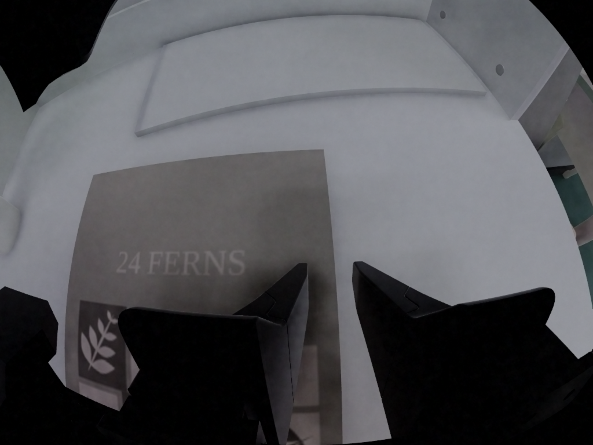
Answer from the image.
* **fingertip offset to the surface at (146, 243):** left: 0.102 meters, up: 0.003 meters, forward: 0.020 meters
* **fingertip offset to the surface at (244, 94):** left: 0.068 meters, up: 0.100 meters, forward: 0.141 meters
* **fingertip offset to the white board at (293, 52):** left: 0.025 meters, up: 0.156 meters, forward: 0.188 meters
